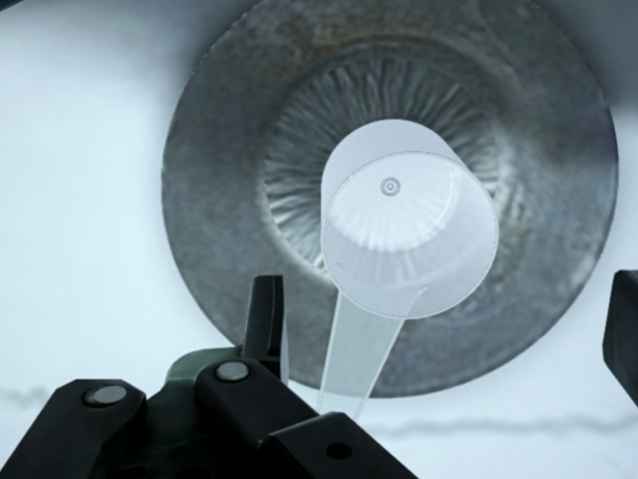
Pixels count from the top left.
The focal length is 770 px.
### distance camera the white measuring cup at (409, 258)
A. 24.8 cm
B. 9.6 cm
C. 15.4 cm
A

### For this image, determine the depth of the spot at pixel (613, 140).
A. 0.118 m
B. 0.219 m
B

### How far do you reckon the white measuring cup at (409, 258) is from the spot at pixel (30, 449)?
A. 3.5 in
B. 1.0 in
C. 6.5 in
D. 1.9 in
C

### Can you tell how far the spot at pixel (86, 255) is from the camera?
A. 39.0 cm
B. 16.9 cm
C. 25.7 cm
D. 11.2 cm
C

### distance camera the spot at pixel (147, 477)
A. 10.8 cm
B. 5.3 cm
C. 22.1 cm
A

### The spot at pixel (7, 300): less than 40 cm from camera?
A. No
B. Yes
B

